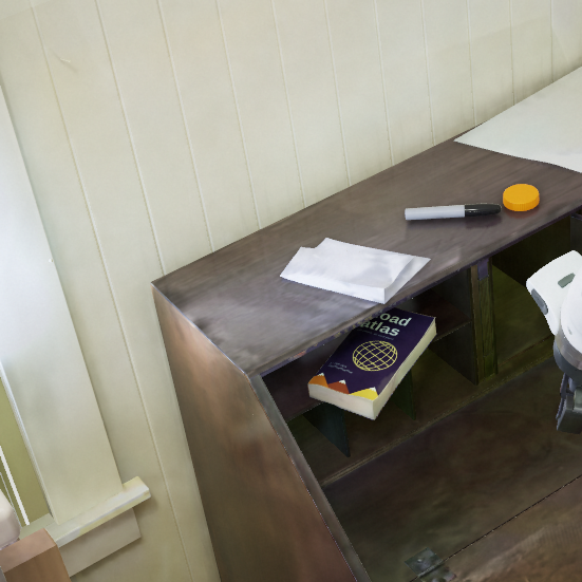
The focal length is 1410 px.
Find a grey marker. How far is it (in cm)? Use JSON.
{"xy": [409, 211], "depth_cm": 205.1}
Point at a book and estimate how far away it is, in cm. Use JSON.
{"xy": [356, 363], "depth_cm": 196.3}
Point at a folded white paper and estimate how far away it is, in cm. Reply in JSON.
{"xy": [345, 260], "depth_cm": 199.7}
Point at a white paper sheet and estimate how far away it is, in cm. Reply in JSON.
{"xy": [576, 109], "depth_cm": 224.1}
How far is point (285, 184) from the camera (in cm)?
210.5
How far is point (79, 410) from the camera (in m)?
2.068
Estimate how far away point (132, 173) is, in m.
1.938
